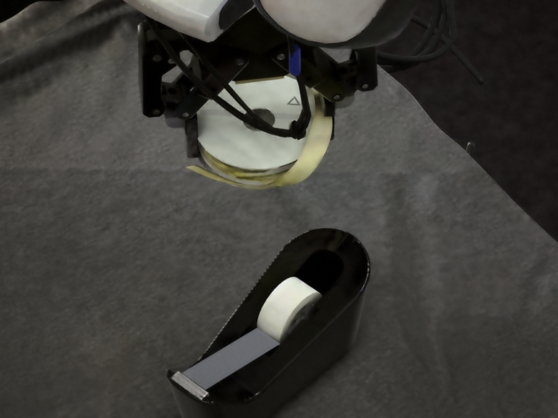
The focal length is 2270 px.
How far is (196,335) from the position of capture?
1468 millimetres

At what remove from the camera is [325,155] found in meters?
1.570

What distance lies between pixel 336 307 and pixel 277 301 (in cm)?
3.8

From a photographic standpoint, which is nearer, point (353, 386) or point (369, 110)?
point (353, 386)

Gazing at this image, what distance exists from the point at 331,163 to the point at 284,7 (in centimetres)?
43.3

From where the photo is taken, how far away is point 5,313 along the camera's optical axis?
1.478 metres

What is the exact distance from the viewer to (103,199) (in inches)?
60.66

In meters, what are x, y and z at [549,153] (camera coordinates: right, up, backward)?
(0.303, 0.062, -2.536)

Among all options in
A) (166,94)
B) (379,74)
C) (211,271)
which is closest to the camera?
(166,94)

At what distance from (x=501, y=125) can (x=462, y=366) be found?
113.2cm

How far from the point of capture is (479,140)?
2547mm

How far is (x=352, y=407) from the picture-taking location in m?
1.433

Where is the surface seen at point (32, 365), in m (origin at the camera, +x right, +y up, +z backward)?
(-0.158, -0.101, -1.451)

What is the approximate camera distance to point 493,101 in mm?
2585

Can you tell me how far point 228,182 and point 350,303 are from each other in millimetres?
108

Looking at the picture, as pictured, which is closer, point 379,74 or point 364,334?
point 364,334

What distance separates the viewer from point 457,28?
8.726ft
